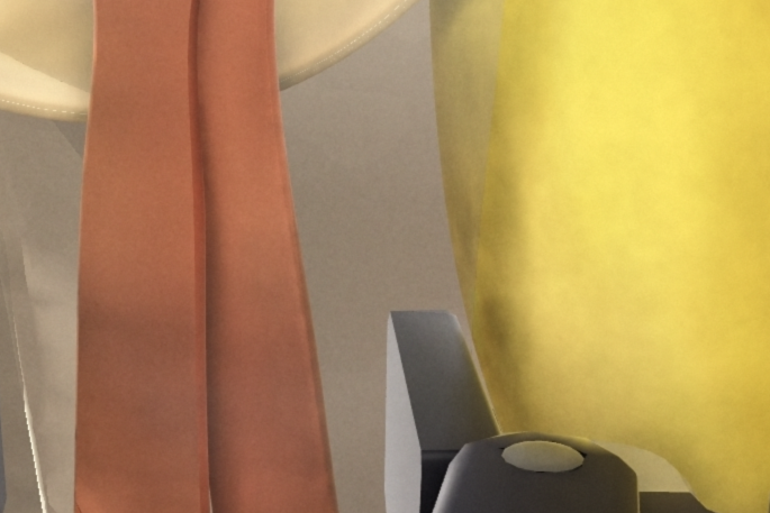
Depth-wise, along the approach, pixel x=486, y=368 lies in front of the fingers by 1.3 centimeters.
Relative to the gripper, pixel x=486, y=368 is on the right.
